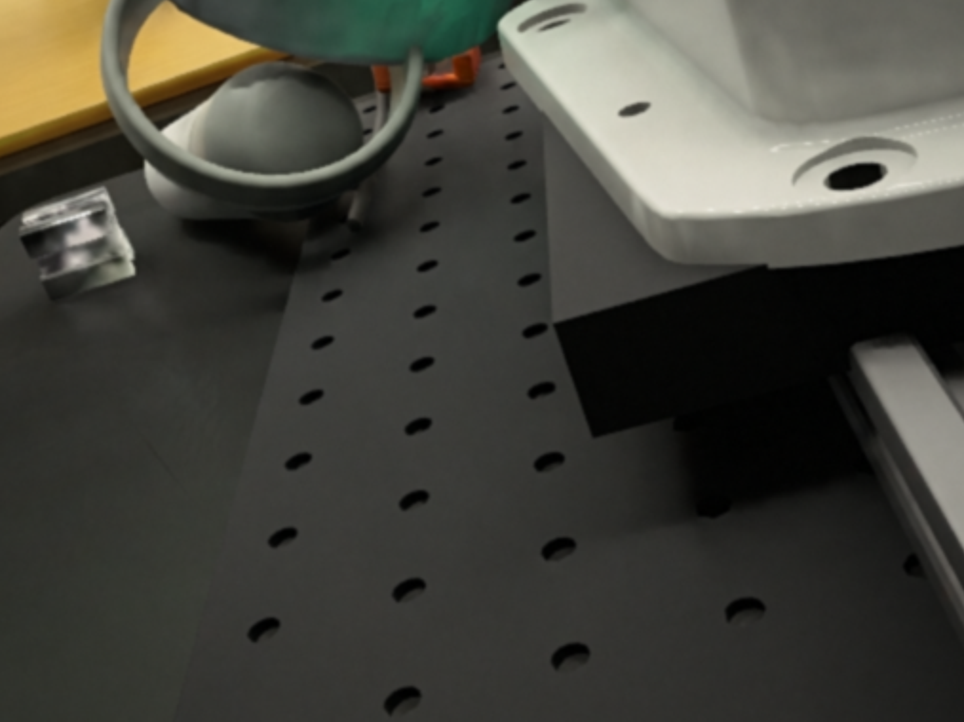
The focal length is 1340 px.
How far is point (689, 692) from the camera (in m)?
0.176
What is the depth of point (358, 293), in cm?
33.0
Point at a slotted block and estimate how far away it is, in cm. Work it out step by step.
Position in the image: (69, 242)
Opposite edges: (35, 258), (123, 229)
Size in the image = √((123 − 35)² + (258 − 229)²) = 93 px
Actual size ≈ 2.9 cm
Depth = focal length × actual size / size in the image = 1340 × 2.9 / 93 = 41.8 cm
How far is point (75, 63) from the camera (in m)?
0.674
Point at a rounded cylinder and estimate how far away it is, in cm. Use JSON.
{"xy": [312, 152], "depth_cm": 36.3}
